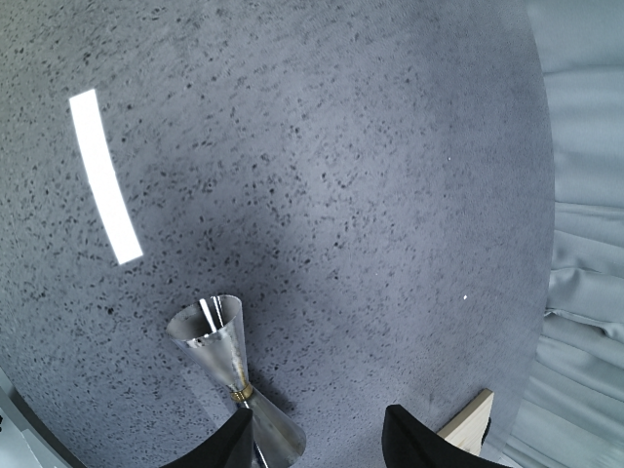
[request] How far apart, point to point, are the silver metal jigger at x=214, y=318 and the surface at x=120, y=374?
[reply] approx. 0.072 m
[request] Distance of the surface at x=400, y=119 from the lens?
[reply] approx. 0.198 m
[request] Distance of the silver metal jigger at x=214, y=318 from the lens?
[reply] approx. 0.160 m
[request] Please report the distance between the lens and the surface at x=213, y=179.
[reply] approx. 0.152 m
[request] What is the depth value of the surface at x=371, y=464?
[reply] approx. 0.274 m
